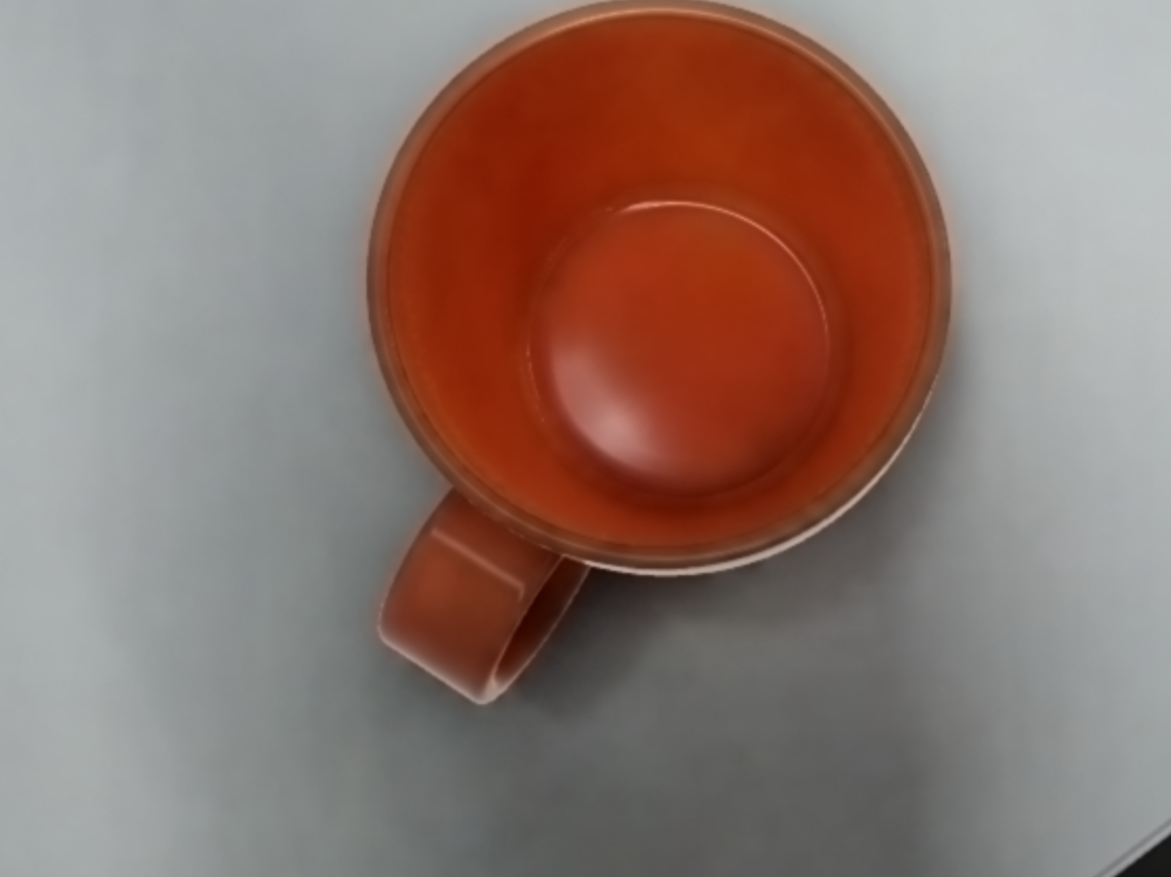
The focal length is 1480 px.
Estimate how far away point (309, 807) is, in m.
0.178
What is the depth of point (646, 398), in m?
0.185
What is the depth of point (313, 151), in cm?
19.5
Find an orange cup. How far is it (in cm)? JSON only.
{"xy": [703, 280], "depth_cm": 18.8}
